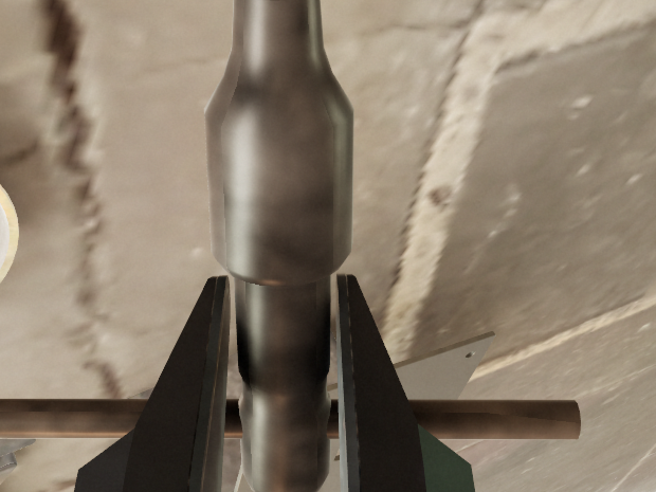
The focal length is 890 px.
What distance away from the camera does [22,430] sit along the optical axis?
0.117 metres

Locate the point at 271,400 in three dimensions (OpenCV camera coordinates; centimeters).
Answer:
(-0.7, 1.9, 11.1)

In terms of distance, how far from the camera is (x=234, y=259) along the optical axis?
10.0 centimetres

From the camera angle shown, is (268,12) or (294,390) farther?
(294,390)

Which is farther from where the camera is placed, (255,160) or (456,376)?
(456,376)

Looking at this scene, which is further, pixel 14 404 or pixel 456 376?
pixel 456 376

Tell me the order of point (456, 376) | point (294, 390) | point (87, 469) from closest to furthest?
point (87, 469)
point (294, 390)
point (456, 376)

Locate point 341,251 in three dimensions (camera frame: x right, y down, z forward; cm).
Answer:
(0.2, 0.1, 10.2)

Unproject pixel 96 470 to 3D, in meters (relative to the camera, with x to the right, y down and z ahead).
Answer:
(-0.023, 0.022, 0.088)

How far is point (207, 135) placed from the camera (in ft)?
0.318

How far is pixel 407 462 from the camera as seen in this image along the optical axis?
0.291ft

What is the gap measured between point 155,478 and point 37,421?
37 mm

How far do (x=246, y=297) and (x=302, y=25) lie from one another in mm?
33

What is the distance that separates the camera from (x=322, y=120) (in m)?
0.093

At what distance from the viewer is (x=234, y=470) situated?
38.6cm

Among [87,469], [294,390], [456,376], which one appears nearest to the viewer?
[87,469]

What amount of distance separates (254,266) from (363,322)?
0.017 meters

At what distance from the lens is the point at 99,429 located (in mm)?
117

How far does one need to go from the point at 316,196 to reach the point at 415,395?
0.298m

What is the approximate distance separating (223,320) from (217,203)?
1.8 centimetres

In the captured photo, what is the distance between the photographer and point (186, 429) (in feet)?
0.302

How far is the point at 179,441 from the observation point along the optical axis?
90 millimetres

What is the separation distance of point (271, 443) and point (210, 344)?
0.061 ft
